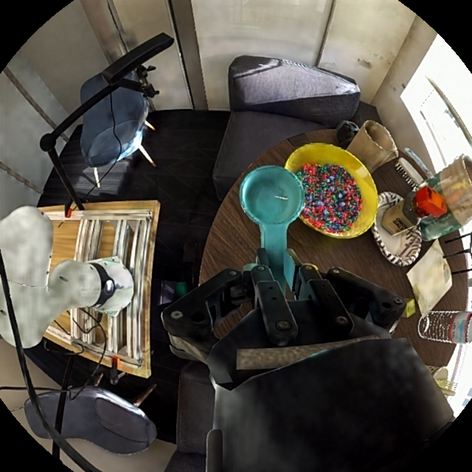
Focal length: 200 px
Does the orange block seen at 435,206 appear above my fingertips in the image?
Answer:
yes
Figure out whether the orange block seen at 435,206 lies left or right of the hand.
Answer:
right
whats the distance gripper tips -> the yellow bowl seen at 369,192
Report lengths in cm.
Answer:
25.7 centimetres
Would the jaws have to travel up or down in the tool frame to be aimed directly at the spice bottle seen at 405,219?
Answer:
up
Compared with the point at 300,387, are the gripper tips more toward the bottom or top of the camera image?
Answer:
top
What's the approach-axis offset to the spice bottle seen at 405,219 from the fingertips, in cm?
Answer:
10.6 centimetres
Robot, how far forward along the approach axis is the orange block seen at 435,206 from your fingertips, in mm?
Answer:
52 millimetres
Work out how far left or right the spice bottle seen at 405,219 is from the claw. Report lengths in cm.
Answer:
26.9 centimetres to the right
